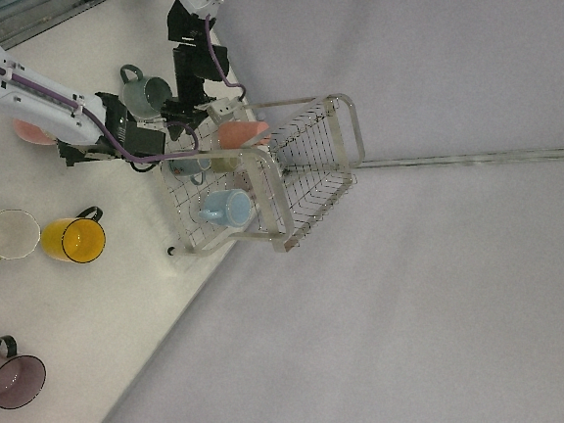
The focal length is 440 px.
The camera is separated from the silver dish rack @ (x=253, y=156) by 0.843 m.
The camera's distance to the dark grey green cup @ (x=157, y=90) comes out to 1.102 m.
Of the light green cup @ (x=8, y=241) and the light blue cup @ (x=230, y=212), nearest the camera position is the light green cup.
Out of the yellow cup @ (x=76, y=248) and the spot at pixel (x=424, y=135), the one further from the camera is the spot at pixel (x=424, y=135).
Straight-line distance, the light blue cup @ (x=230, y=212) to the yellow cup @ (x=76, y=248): 0.360 m.
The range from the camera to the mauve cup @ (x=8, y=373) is 0.866 m.
